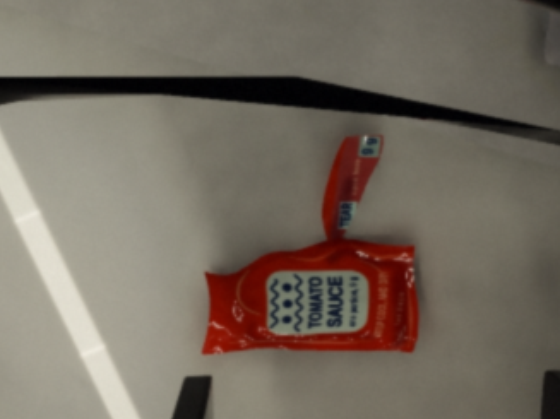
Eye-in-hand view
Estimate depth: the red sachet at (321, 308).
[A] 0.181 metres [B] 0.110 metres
A
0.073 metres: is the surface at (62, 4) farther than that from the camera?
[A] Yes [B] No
A
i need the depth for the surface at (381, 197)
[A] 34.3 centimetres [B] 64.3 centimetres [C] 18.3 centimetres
C
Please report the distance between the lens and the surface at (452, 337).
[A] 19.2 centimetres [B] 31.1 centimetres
A
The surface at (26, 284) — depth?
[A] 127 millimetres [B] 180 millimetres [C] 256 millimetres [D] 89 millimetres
B
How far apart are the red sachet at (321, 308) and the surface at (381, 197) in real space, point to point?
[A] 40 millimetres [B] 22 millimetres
A
